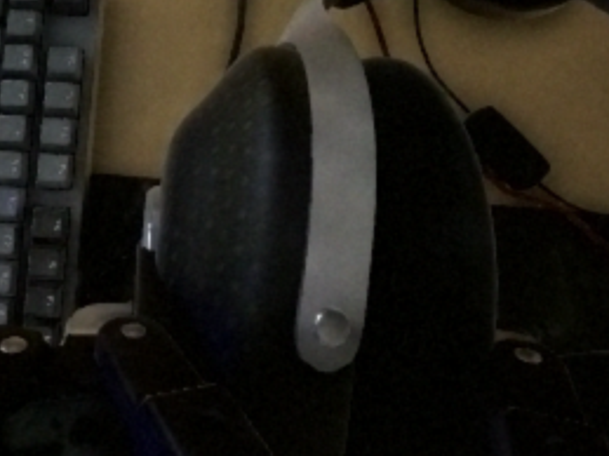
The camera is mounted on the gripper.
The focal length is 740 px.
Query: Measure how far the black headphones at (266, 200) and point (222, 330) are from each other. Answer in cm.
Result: 2.3 centimetres or so.
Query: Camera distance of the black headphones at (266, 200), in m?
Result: About 0.126 metres.
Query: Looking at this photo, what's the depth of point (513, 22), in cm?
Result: I'd say 46.2 centimetres.
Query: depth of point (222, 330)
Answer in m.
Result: The depth is 0.127 metres.
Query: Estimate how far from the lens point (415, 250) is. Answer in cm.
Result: Point (415, 250) sits about 12.9 centimetres away.
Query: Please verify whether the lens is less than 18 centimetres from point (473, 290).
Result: Yes.
